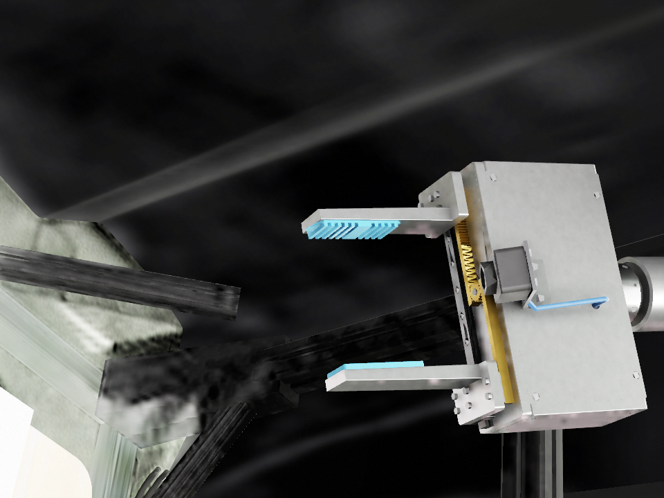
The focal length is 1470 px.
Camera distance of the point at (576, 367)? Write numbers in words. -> Seventy-nine centimetres.
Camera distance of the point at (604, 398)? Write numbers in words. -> Seventy-nine centimetres.
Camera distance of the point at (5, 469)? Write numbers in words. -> One hundred six centimetres.
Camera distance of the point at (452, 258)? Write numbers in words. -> Eighty-two centimetres.
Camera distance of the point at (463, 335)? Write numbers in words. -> Eighty-one centimetres.
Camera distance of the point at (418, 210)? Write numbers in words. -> Seventy-nine centimetres.
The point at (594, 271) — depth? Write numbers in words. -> Eighty-two centimetres.
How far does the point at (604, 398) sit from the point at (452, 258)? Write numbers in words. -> Eleven centimetres.
